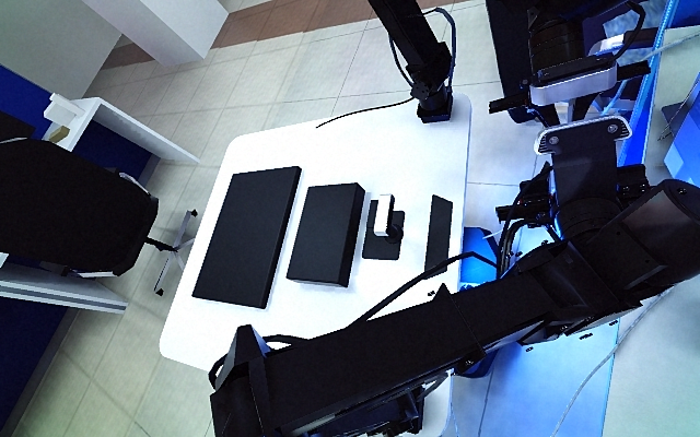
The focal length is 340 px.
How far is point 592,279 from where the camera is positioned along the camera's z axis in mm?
242

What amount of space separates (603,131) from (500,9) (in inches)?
65.97

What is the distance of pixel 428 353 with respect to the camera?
0.207 metres

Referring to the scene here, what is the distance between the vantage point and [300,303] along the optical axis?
2.457ft

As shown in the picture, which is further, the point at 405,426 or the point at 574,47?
the point at 405,426

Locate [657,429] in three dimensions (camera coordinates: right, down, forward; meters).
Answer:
(0.384, 0.264, 0.418)

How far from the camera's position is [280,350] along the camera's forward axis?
8.12 inches

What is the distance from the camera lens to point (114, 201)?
5.359ft

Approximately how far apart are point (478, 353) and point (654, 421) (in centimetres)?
40.4

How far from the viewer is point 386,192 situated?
0.751 meters

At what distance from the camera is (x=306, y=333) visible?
2.332 feet

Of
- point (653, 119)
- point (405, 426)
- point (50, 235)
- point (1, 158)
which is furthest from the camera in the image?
point (50, 235)

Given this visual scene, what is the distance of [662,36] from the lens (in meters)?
0.606

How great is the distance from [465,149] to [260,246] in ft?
1.752

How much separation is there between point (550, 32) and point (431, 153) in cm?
35.5

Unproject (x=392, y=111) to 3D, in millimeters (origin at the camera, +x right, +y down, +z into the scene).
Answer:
(105, -266, 837)

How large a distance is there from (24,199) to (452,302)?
1760 millimetres

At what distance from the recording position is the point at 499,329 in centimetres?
21.9

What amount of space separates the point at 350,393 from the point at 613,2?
0.439 metres

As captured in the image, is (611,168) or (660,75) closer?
(611,168)

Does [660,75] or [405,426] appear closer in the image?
[405,426]

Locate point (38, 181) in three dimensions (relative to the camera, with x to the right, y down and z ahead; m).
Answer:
(-1.268, -0.149, 1.366)

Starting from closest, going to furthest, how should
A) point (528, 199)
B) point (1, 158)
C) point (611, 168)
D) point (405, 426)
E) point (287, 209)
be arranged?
point (611, 168)
point (528, 199)
point (405, 426)
point (287, 209)
point (1, 158)
